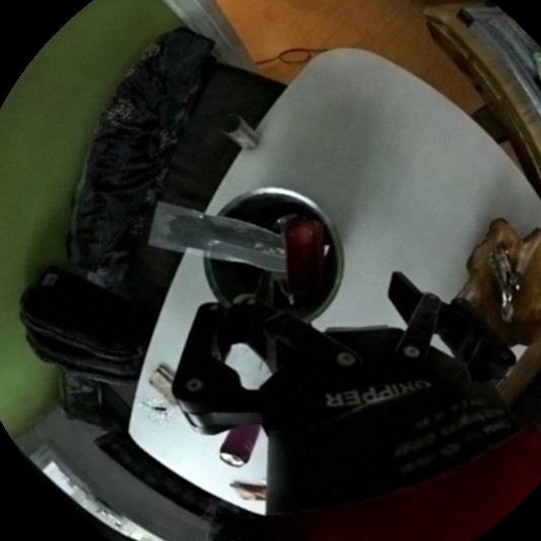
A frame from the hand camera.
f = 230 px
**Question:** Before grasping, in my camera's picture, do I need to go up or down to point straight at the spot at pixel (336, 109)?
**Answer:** up

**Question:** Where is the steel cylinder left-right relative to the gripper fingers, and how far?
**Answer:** left by 10.0 cm

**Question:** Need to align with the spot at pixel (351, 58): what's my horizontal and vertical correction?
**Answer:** right by 8.2 cm; up by 30.6 cm

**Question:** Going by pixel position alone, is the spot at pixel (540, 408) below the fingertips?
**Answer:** yes

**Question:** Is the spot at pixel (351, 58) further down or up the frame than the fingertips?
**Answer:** up

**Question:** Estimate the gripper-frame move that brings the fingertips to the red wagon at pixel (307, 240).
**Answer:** left by 0.8 cm; down by 1.3 cm; forward by 13.0 cm

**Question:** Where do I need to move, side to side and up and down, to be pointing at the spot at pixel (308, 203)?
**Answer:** left by 1.0 cm; up by 4.0 cm

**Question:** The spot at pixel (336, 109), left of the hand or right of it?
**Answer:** right

